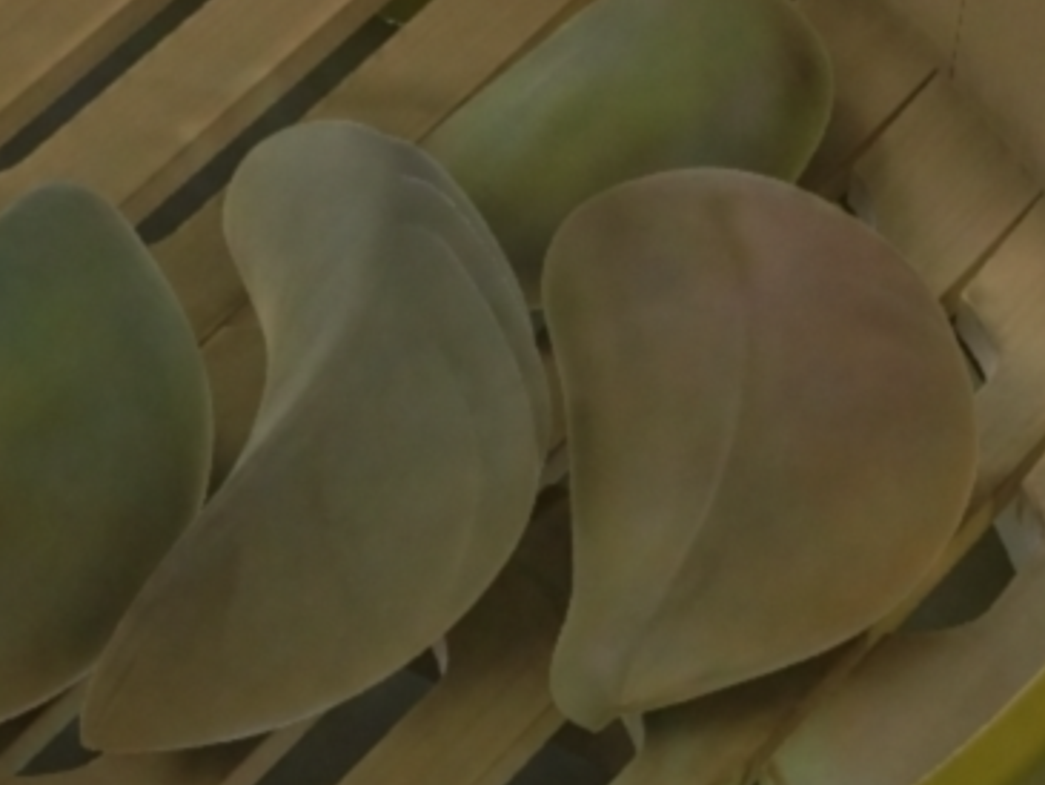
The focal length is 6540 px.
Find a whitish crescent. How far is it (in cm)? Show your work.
Pixel: (264, 608)
Edge pixels: (274, 727), (433, 161)
Apparent size = √((433 − 274)² + (727 − 161)²) = 588 px
Real size ≈ 4.2 cm
Distance from the camera = focal length × real size / apparent size = 6540 × 4.2 / 588 = 46.7 cm
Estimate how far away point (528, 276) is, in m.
0.49
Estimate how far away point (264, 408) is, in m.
0.46
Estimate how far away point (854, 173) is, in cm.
51.0
